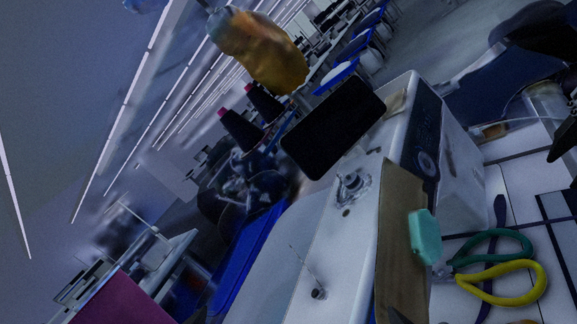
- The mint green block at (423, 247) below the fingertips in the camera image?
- No.
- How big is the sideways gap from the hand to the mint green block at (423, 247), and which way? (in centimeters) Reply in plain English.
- The lateral move that lines the hand up with the mint green block at (423, 247) is 11.9 centimeters right.
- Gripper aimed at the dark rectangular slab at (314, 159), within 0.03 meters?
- No
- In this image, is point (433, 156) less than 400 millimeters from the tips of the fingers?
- Yes
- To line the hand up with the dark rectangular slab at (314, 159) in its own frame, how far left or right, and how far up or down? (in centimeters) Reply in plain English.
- To center the dark rectangular slab at (314, 159) on the tool axis, the gripper moves 2.5 centimeters right and 5.1 centimeters up.
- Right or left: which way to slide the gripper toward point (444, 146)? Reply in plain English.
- Relative to the end effector, point (444, 146) falls on the right.
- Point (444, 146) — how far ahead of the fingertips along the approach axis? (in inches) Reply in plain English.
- Moving straight along its axis, the tool tip reaches the level of point (444, 146) after 10.3 inches.
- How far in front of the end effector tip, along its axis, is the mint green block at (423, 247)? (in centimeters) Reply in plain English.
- Only counting the approach direction, the mint green block at (423, 247) is forward of the fingertip plane by 10.9 centimeters.
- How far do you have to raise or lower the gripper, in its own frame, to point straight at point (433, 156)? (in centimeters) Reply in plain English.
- For the arm to point straight at point (433, 156), its up/down shift in the tool frame is 5.4 centimeters up.
